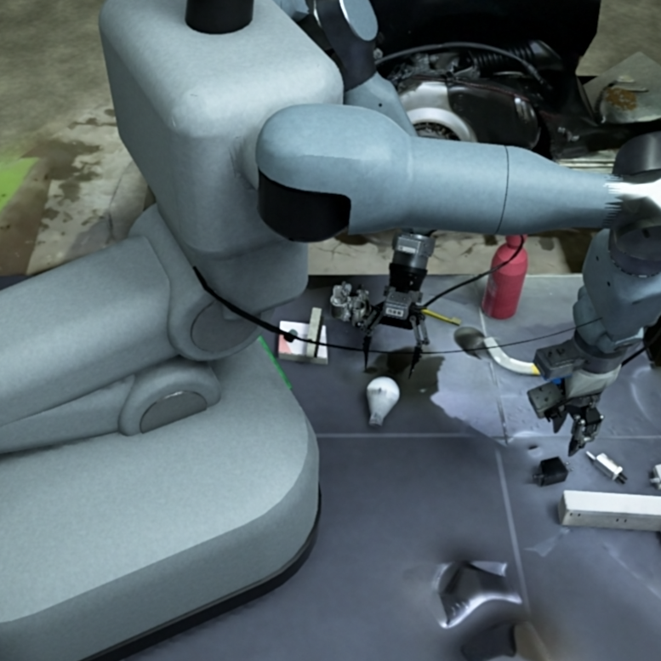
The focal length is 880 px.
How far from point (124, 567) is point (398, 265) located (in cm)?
69.6

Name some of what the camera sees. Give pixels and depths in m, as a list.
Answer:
- glass bulb (378,401): 1.547 m

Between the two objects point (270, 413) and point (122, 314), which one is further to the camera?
point (270, 413)

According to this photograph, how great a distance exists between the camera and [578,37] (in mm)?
1758

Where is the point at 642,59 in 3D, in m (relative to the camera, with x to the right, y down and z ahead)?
(0.740, -0.642, 2.097)

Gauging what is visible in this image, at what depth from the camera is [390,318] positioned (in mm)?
1549

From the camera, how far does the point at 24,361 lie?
1064 millimetres

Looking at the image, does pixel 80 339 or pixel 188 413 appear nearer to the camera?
pixel 80 339

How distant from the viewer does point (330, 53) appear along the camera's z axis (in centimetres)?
181.5

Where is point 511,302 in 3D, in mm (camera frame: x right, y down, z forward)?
(348, -54, 1703)

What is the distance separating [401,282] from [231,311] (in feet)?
1.561

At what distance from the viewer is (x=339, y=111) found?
0.835 metres

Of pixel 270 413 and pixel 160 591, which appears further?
pixel 270 413

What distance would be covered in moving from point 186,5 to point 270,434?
0.583 meters

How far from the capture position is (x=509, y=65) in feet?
5.930

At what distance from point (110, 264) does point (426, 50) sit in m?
0.948

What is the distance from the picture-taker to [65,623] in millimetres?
1094

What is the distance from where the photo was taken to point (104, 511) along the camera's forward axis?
1135 mm
